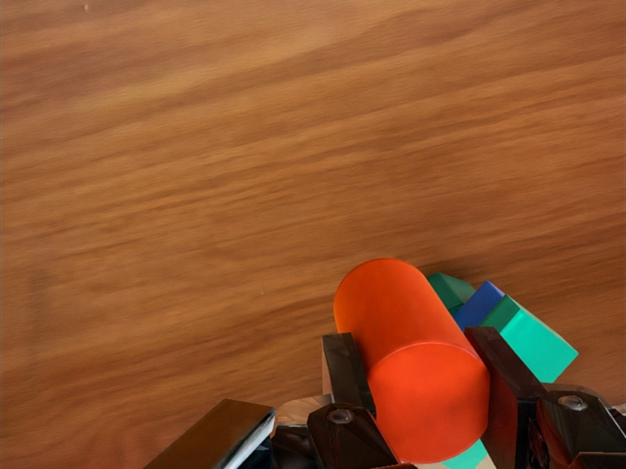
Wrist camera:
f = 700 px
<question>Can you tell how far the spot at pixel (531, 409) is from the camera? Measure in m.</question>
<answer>0.131 m</answer>
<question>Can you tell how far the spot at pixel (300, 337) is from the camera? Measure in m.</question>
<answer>0.321 m</answer>
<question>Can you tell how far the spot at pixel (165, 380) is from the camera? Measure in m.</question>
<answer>0.321 m</answer>
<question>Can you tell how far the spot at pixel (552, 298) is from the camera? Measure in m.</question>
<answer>0.327 m</answer>
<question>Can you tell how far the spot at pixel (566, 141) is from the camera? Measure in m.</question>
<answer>0.307 m</answer>
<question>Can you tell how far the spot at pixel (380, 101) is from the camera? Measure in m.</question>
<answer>0.295 m</answer>
